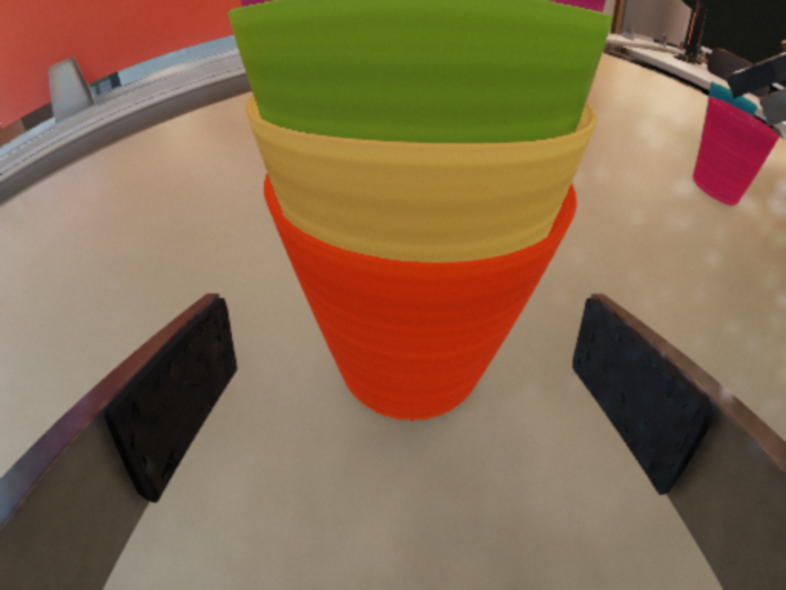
Please find the distance between the pink plastic cup at column 737, row 149 and the gripper's fingertips. I need it in cm. Round it.
33cm
Current distance from fingertips to the point at column 180, row 151 (cm)? Round it.
32cm
Before grasping the point at column 321, row 421, what lateral and vertical alignment move is needed (cm)? Round it.
3cm to the left / 4cm down
Report the distance the point at column 275, row 255 lies ahead of the fingertips along the gripper's heading. I need it in cm. Round it.
10cm
I need to line up with the point at column 275, row 255. How far sideways (cm)? Round it.
6cm to the left
What depth would a depth sensor at the camera report for the point at column 321, row 421 (cm)? Round it.
13cm
